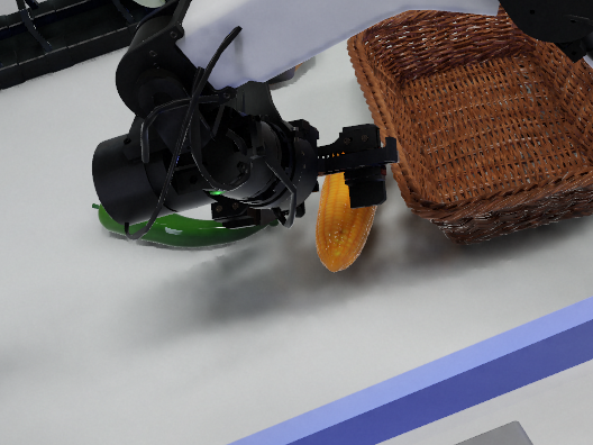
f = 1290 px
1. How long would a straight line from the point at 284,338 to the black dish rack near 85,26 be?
Approximately 21.1 in.
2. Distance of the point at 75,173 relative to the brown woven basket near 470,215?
Approximately 16.2 in.
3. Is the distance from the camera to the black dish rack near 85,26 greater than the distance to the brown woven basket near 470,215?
Yes.
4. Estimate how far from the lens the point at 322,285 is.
Approximately 39.7 in.
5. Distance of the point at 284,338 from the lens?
Approximately 38.4 in.
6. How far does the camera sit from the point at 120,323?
Approximately 40.3 in.
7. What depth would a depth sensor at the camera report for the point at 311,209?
Approximately 42.6 in.
